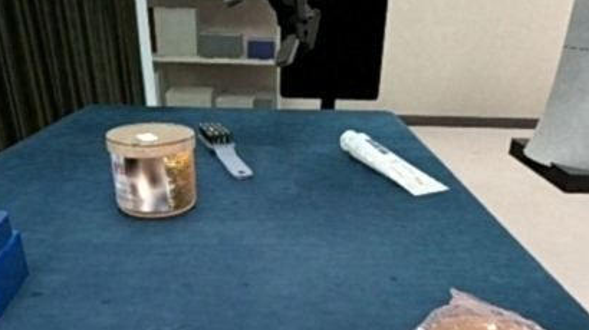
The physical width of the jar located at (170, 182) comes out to 76 millimetres.
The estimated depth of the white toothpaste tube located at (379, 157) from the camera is 639 millimetres.
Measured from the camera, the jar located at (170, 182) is 476 millimetres away.
